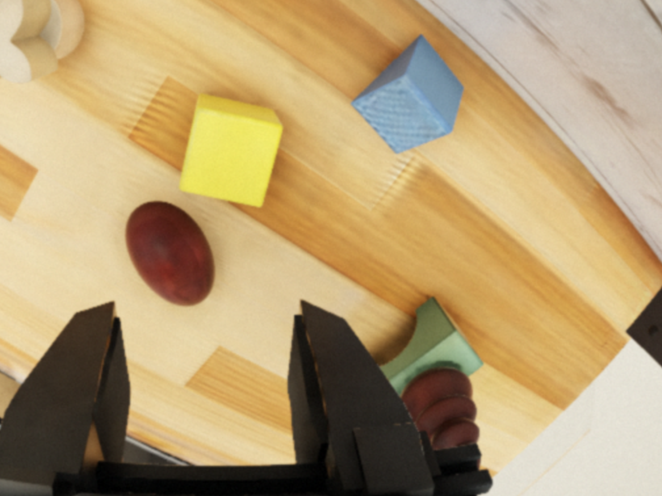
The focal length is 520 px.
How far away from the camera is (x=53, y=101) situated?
0.554 feet

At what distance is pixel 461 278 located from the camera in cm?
24.2

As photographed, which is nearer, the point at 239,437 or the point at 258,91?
the point at 258,91

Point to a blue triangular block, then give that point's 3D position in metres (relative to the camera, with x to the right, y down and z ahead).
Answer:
[403, 89], at (0.027, -0.055, 0.178)

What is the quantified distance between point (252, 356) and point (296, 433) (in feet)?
0.447

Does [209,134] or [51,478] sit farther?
[209,134]

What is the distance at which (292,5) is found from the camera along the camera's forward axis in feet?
0.569

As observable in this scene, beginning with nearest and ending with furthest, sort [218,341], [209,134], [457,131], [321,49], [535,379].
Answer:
[209,134] < [321,49] < [457,131] < [218,341] < [535,379]

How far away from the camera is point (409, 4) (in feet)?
0.597

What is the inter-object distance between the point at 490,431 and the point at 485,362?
0.199 ft

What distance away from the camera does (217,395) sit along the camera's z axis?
245 mm

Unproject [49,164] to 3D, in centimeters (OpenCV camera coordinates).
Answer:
(-10.9, -3.1, 17.9)

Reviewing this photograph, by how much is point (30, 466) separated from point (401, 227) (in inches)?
7.04

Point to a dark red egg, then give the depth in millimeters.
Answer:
(174, 252), 191 millimeters

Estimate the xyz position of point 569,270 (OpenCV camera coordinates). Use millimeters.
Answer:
(126, 15, 257)

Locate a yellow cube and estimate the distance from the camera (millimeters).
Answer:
(221, 135), 161 millimeters

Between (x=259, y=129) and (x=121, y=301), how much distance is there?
104mm

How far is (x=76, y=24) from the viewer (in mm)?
148

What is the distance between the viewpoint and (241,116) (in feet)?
0.526

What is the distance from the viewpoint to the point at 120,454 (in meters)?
0.096
